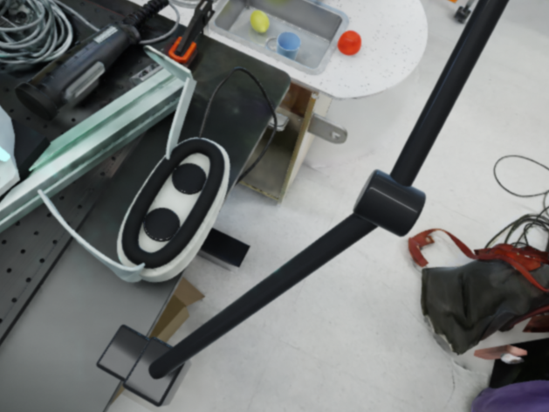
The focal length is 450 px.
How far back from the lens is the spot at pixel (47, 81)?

Its depth is about 549 millimetres.

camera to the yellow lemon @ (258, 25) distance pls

Its depth is about 940 millimetres.

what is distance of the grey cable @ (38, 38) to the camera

It's roughly 595 millimetres from the lens.

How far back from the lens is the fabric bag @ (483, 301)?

1031 millimetres or so.

